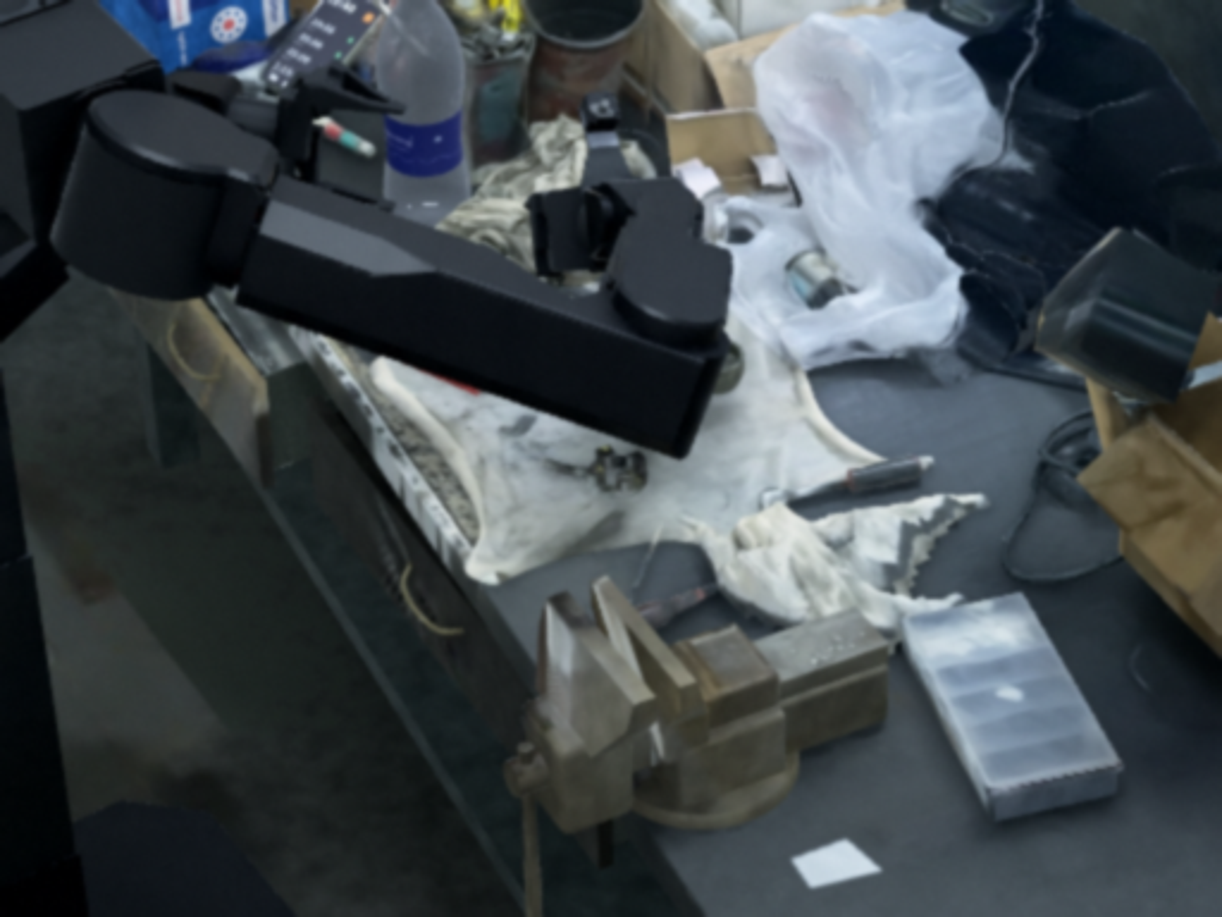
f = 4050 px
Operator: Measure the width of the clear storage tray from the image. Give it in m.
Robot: 0.11
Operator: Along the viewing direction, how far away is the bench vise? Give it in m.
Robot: 3.09
